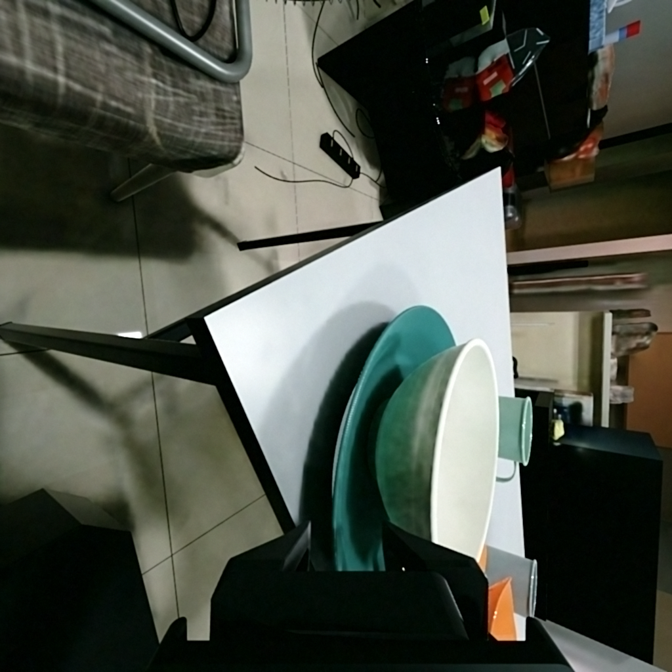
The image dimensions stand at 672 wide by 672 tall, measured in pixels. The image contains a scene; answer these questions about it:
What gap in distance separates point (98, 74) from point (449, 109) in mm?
1336

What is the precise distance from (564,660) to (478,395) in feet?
0.778

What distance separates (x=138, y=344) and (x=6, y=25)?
1.041 feet

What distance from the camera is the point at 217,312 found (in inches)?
6.13

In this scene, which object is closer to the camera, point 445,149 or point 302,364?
point 302,364

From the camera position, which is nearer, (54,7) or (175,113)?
(54,7)

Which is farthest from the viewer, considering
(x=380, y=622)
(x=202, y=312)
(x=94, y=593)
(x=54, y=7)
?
(x=94, y=593)

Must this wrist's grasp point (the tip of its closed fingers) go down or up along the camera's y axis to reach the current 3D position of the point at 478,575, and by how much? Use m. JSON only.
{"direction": "up", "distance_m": 0.029}

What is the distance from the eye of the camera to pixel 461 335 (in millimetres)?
480

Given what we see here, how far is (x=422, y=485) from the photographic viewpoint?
7.02 inches

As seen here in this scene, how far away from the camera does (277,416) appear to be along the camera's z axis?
18.8 centimetres

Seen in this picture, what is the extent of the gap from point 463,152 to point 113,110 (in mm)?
1490

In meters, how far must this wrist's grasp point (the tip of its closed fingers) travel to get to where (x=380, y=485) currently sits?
0.048

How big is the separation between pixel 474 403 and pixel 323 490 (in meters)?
0.163

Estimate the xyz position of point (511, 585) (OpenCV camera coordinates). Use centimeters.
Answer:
(27.9, 39.7, 53.6)

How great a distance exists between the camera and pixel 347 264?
0.242 metres

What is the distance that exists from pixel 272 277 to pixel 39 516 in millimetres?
689

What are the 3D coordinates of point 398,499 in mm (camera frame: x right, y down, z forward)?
(36, 94, 194)

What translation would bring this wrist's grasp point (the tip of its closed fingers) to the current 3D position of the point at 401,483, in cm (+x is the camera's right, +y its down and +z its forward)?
(3.2, -2.1, 1.2)

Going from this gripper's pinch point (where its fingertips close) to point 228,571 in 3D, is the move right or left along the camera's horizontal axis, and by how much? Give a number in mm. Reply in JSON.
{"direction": "left", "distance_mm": 39}

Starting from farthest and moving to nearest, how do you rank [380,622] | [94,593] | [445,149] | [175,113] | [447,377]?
1. [445,149]
2. [94,593]
3. [175,113]
4. [447,377]
5. [380,622]

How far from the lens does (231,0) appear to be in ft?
1.689

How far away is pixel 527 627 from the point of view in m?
0.089

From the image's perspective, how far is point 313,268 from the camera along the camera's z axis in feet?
0.692

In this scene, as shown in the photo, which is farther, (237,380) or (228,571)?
(237,380)

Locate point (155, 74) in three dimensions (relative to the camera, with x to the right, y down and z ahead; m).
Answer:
(-0.227, -0.328, 0.423)

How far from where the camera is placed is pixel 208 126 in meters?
0.484
